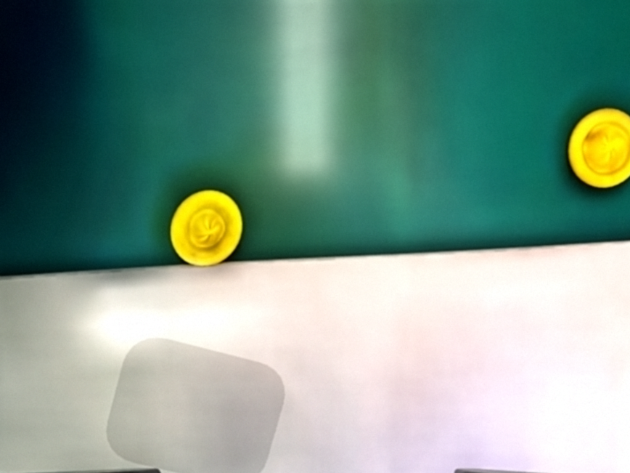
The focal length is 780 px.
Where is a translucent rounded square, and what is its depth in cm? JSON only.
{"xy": [169, 427], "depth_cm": 21.1}
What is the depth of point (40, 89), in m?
0.20
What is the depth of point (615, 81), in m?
0.21
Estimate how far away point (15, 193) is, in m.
0.20
